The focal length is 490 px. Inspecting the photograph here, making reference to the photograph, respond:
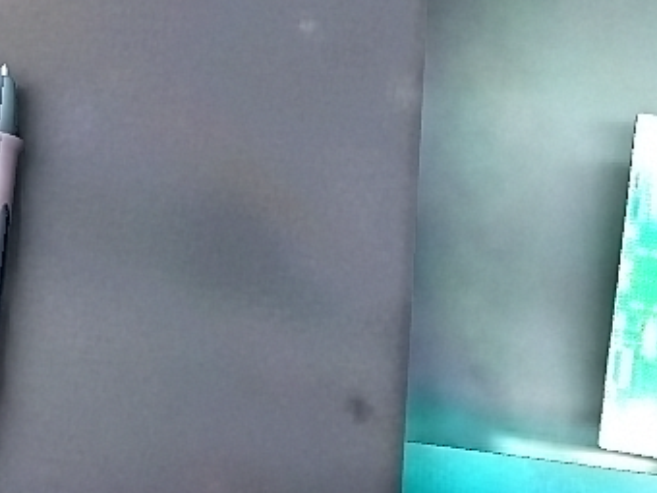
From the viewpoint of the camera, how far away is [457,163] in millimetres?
247

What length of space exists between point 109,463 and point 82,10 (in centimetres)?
14.7

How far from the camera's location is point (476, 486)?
8.38 inches

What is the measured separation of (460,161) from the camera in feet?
0.811

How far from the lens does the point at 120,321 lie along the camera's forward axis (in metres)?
0.164

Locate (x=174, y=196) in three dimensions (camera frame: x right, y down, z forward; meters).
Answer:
(-0.047, -0.015, 0.168)

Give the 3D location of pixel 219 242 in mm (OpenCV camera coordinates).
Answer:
(-32, 0, 163)

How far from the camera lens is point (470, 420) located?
22.6cm

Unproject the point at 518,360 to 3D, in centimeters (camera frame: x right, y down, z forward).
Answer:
(9.5, 5.7, 22.7)

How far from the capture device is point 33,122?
0.179 m

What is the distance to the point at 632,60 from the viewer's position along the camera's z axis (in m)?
0.240

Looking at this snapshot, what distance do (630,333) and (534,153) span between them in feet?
0.331

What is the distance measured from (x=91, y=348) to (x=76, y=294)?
18 millimetres

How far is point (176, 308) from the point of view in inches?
6.37

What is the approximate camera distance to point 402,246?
0.502 ft
